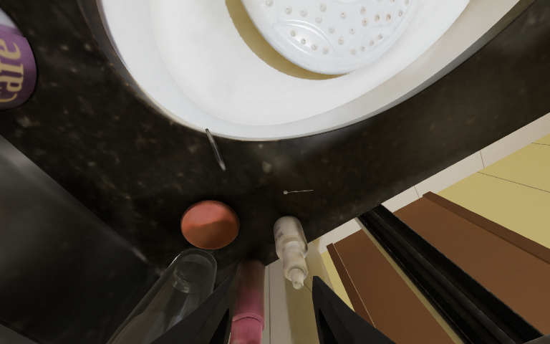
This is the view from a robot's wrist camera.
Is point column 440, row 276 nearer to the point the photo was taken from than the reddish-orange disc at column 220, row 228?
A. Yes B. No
B

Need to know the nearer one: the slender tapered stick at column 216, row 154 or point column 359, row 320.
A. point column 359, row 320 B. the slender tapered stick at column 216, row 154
A

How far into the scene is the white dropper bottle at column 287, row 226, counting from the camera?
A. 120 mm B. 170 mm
B

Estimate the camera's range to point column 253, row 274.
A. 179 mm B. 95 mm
A

